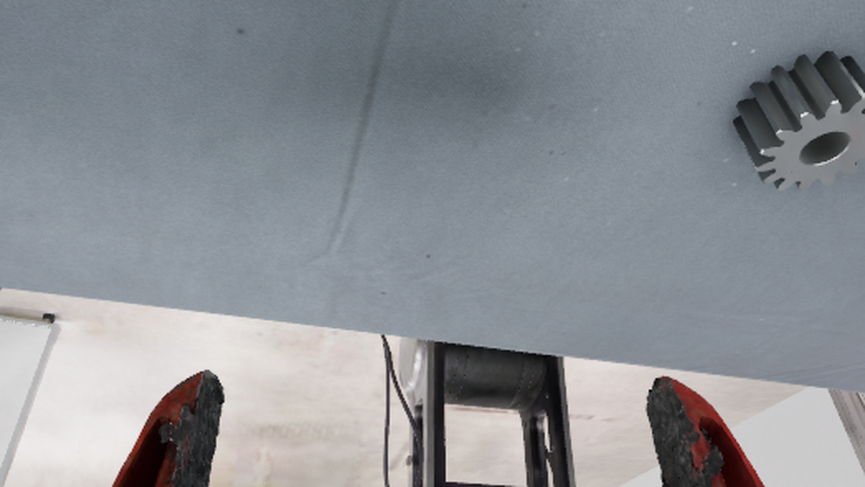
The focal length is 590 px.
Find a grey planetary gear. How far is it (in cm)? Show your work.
Position in the image: (806, 106)
Edges: (790, 71), (840, 170)
Apparent size = sqrt((840 - 790)^2 + (170 - 71)^2) = 111 px
Real size: about 3.9 cm
Depth = focal length * real size / apparent size = 590 * 3.9 / 111 = 20.7 cm
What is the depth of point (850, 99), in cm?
18.6
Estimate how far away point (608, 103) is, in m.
0.213
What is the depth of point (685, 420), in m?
0.104
